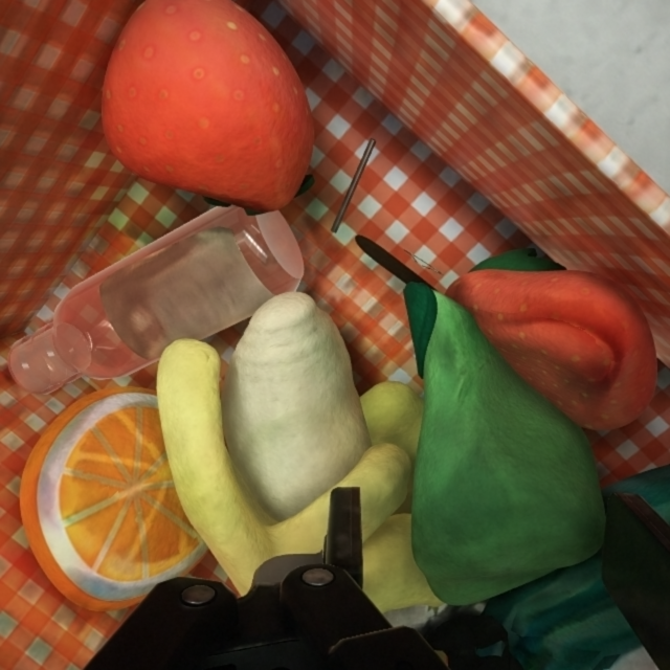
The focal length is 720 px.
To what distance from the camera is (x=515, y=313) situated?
16.1 centimetres

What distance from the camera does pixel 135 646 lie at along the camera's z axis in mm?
96

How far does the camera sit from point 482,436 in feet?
0.531

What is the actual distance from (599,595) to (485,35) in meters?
0.136

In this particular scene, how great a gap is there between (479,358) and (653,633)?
0.066 m

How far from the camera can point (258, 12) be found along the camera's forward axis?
19.4 centimetres

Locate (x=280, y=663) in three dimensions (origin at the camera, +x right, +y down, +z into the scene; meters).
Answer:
(-0.008, 0.049, 0.108)

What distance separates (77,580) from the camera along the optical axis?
0.183 metres

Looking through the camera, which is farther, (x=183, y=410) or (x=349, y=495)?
(x=183, y=410)

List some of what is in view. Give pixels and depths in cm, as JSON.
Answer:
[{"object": "red plush strawberry", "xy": [613, 349], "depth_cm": 15.0}, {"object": "small pink bottle", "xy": [226, 287], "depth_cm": 18.9}, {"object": "green toy", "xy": [518, 499], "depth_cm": 15.9}]

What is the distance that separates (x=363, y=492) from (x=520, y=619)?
0.194 ft

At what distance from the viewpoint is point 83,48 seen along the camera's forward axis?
0.509 feet

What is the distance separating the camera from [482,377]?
0.168m

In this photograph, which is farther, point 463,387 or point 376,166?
point 376,166

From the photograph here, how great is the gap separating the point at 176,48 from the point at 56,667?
0.490ft

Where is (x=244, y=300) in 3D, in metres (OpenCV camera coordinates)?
(-0.024, -0.009, 0.193)

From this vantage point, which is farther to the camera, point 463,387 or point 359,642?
point 463,387

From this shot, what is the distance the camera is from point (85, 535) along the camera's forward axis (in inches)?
7.19
